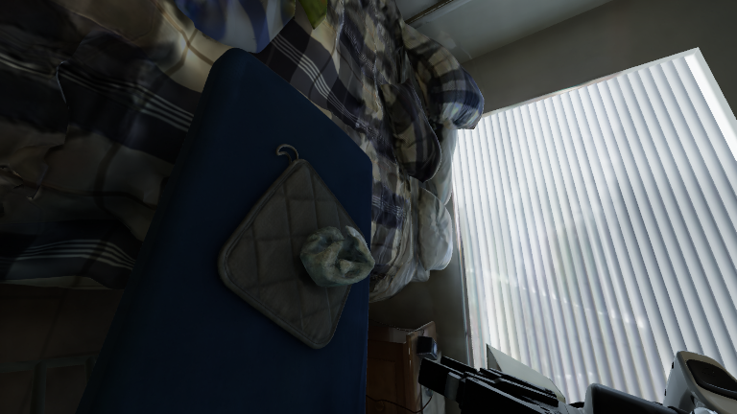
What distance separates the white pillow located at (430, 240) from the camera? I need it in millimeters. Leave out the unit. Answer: 1204
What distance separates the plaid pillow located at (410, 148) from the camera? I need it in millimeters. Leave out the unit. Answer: 1173
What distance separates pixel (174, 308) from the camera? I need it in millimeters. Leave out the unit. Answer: 230
